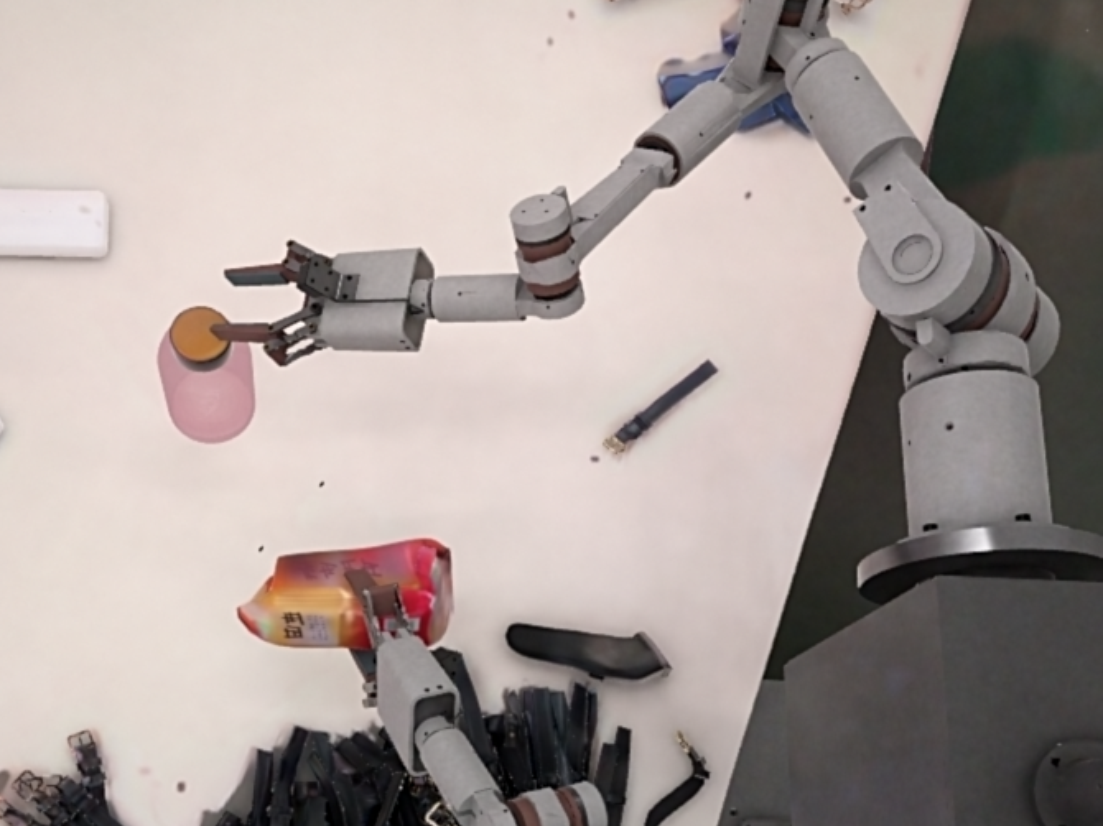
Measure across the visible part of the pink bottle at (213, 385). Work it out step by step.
True size ≈ 9.8 cm
Edges: (163, 385), (255, 385)
Apparent size = 255 - 163 = 92 px
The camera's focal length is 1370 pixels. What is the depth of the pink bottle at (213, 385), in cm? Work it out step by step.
Depth = focal length · true size / apparent size = 1370 · 9.8 / 92 = 145.9 cm
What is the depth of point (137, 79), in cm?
161.1
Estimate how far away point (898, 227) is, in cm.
95.2
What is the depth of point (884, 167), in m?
1.120
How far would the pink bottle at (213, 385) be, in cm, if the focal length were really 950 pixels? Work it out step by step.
Depth = focal length · true size / apparent size = 950 · 9.8 / 92 = 101.2 cm
